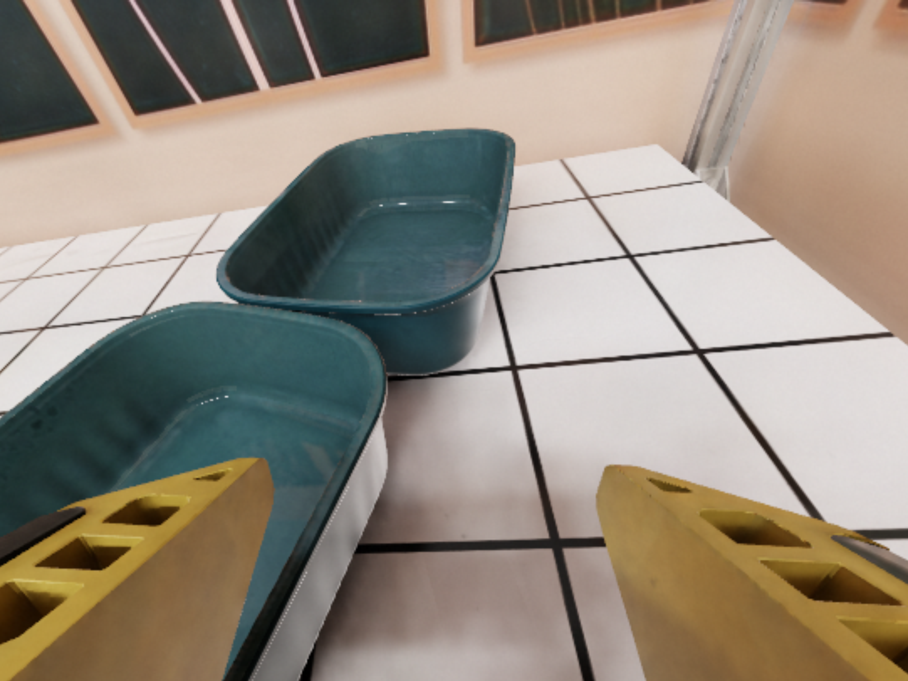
Relative to my fingertips, how far to the side is the teal container located at 380,212? No need to be exact. -> 0.05 m to the left
Please state the horizontal and vertical adjustment that aligns the gripper's axis with the spot at 417,126. No need to be exact. -> 0.02 m to the left, 0.08 m up
Quick check: the spot at 813,441 or the spot at 803,346, which is closer to the claw? -> the spot at 813,441
Given the gripper's current pointing direction, how far ahead of the fingertips is the teal container located at 380,212? No need to be exact. -> approximately 0.34 m
